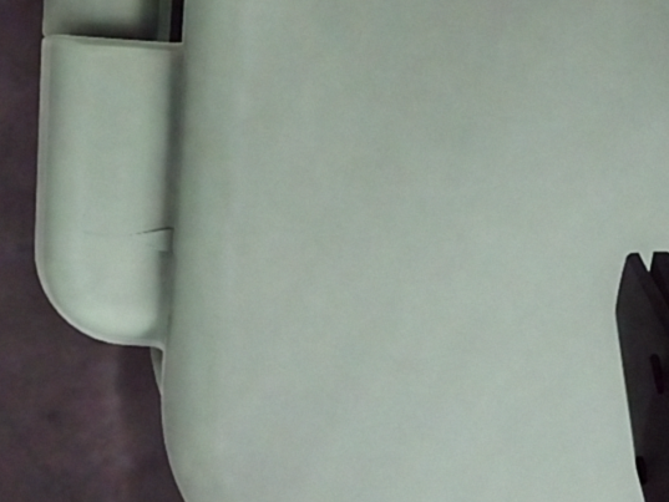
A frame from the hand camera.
- jaw tips to pixel <46, 51> forward along the gripper's pointing direction (inches): 4
- pixel <621, 476> distance from fingertips (inches): 4
